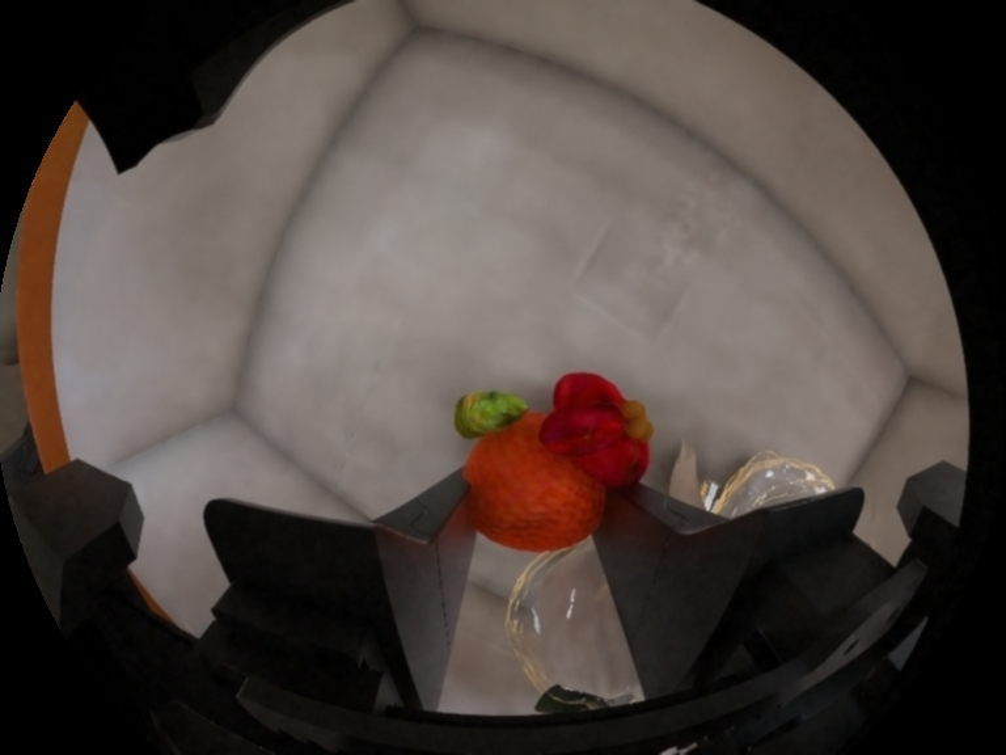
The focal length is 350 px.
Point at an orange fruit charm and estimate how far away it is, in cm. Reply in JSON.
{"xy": [580, 442], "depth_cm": 7.3}
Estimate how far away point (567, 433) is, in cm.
7.3
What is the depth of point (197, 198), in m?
0.07
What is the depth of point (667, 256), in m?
0.10
